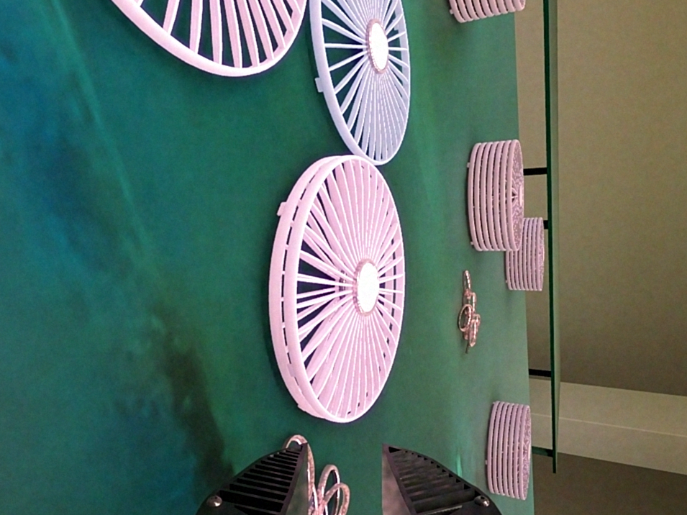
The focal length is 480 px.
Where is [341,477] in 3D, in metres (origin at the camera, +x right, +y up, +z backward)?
(-0.001, -0.128, -0.277)

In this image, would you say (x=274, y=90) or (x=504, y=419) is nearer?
(x=274, y=90)

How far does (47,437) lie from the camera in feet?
0.40

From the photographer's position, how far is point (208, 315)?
175mm

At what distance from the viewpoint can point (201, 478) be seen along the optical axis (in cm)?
17.2

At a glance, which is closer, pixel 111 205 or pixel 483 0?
pixel 111 205

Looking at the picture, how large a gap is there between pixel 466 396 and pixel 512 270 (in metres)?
0.36

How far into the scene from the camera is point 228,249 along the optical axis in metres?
0.18

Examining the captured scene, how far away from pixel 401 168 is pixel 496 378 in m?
0.57

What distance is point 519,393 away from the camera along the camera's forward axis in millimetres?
1169

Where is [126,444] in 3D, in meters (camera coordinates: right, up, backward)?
(-0.066, -0.057, -0.143)

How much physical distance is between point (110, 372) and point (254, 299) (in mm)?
71

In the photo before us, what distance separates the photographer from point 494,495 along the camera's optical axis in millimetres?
815

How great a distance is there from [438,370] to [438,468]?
13.20 inches

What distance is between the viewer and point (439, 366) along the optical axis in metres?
0.48

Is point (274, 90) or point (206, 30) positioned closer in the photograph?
point (206, 30)

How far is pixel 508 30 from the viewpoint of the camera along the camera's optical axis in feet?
3.00
